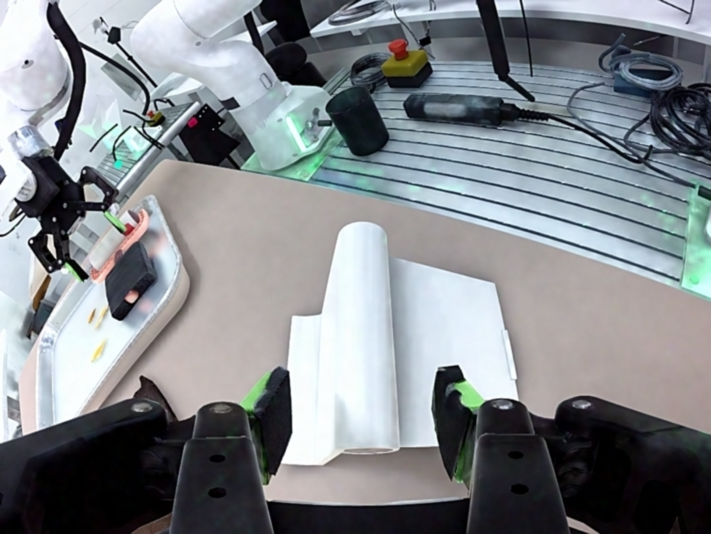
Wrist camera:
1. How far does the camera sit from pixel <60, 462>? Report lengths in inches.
Around 1.6 in
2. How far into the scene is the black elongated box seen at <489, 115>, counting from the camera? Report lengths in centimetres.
Around 49.4 cm
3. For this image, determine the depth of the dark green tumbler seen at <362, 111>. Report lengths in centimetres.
Around 53.1 cm
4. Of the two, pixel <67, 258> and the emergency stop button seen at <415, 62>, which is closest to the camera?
Pixel <67, 258>
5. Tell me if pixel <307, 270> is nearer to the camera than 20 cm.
No
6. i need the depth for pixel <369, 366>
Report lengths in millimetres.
Around 134 mm
